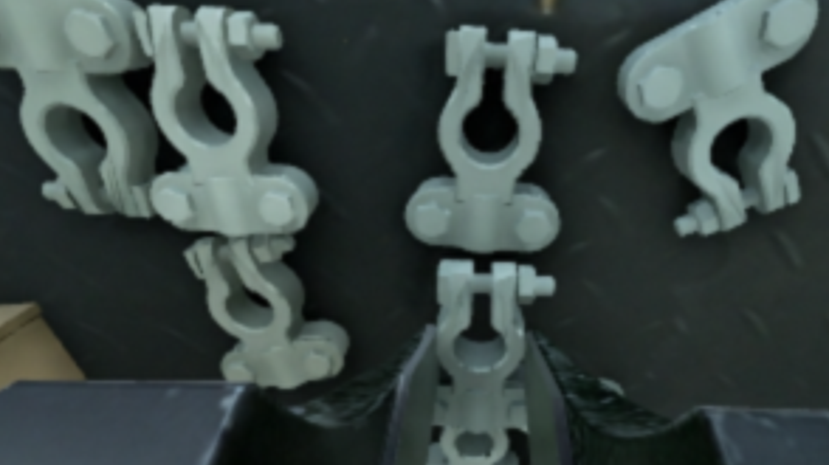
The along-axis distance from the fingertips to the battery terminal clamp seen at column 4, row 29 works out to 1.4 in.
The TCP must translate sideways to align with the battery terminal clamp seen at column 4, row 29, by 4.8 in to the left.
